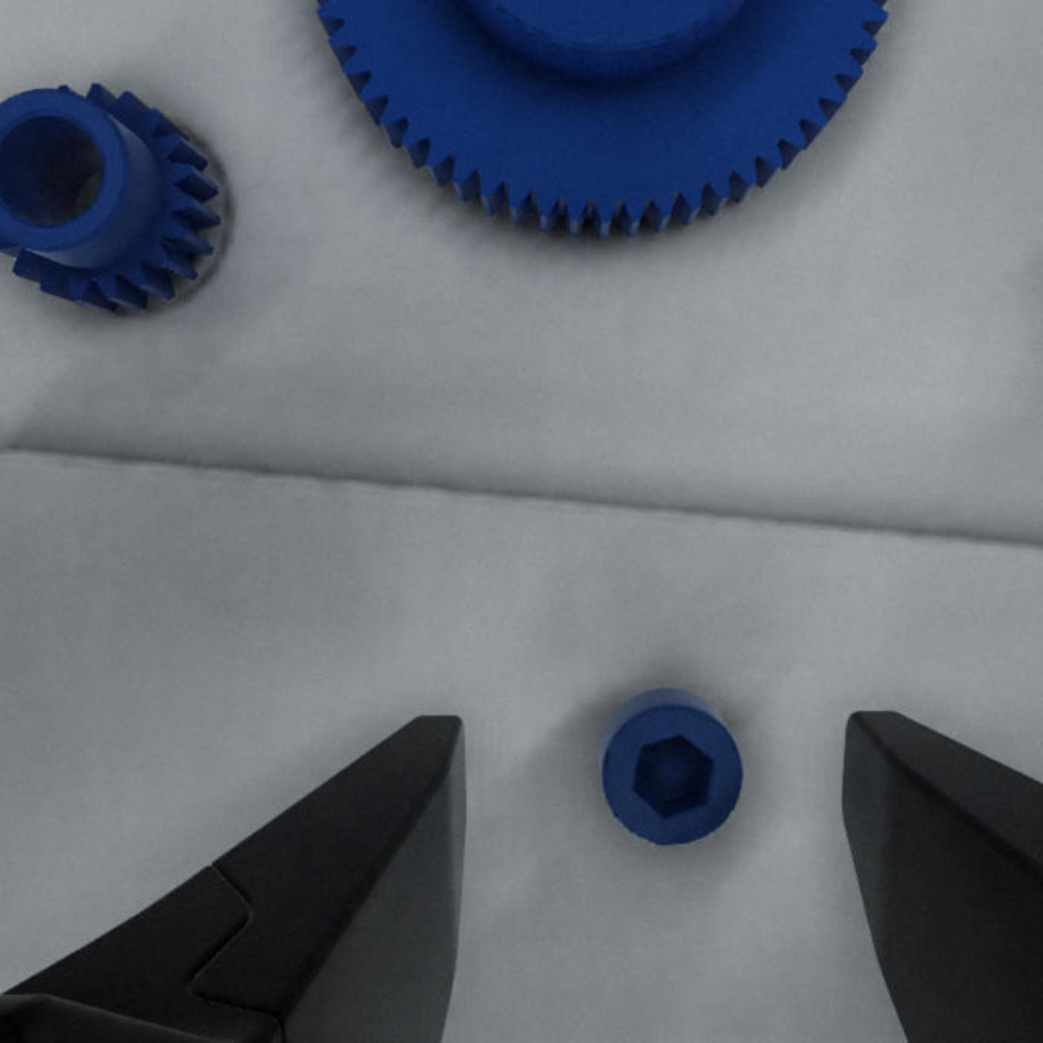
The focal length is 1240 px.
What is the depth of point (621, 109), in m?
0.129
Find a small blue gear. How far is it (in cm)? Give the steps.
Position in the image: (115, 255)
Edges: (106, 89), (106, 310)
Apparent size = 310 - 89 = 221 px
Actual size ≈ 2.3 cm
Depth = focal length · actual size / apparent size = 1240 · 2.3 / 221 = 12.9 cm
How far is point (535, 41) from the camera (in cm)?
12.1
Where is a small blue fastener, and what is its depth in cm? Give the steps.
Position in the image: (699, 779)
Edges: (671, 688), (671, 845)
Apparent size = 845 - 688 = 157 px
Actual size ≈ 1.4 cm
Depth = focal length · actual size / apparent size = 1240 · 1.4 / 157 = 11.1 cm
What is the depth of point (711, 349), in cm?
14.0
